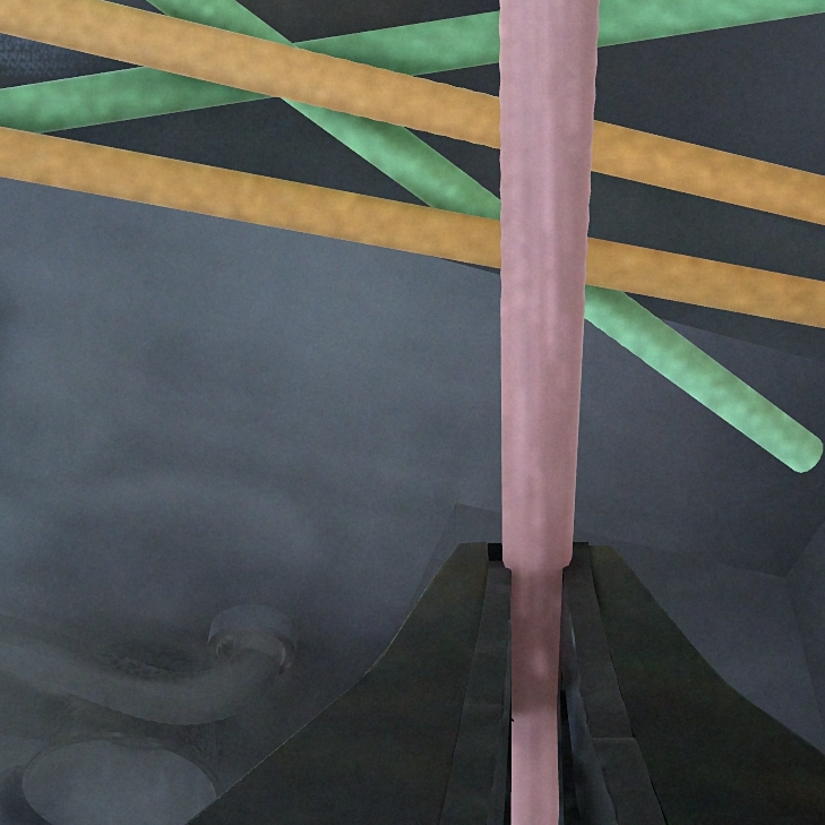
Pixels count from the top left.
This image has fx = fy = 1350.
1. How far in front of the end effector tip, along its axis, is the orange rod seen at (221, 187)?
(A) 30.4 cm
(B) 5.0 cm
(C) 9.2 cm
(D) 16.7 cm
(B) 5.0 cm
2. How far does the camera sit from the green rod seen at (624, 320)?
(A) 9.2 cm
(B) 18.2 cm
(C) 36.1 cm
(B) 18.2 cm
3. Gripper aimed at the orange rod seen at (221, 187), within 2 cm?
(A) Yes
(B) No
(B) No
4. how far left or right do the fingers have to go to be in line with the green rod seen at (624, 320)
1.3 cm right
